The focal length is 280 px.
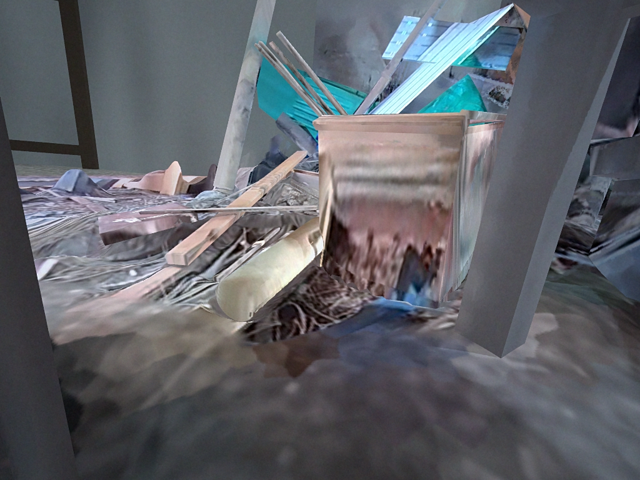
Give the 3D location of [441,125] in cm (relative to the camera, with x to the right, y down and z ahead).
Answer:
(10.8, -10.1, 24.5)

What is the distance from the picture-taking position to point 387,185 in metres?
0.301

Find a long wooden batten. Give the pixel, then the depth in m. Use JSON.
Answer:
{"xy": [202, 234], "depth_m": 0.379}

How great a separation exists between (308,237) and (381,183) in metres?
0.120

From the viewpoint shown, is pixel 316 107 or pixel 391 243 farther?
pixel 316 107

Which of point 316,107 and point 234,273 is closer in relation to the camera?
point 234,273

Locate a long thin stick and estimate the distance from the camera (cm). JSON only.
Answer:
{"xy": [317, 105], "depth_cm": 35.4}

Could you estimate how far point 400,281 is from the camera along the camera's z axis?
31.9 cm

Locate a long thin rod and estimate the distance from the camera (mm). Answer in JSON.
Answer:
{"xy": [149, 212], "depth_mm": 405}

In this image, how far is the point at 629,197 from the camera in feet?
1.036

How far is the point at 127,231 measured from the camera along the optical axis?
381mm

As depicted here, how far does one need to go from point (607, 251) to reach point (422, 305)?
9.58 inches

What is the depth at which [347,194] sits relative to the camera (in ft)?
1.110

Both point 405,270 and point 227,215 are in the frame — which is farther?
point 227,215

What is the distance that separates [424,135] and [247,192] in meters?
0.341

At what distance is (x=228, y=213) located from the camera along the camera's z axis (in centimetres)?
43.5

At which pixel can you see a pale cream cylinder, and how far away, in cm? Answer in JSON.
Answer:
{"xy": [240, 304], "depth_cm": 26.3}

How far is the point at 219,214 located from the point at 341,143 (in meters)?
0.227

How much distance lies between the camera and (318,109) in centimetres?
35.2

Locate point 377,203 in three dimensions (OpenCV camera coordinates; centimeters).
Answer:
(6.6, -4.2, 31.4)

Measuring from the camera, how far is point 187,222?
44.1cm
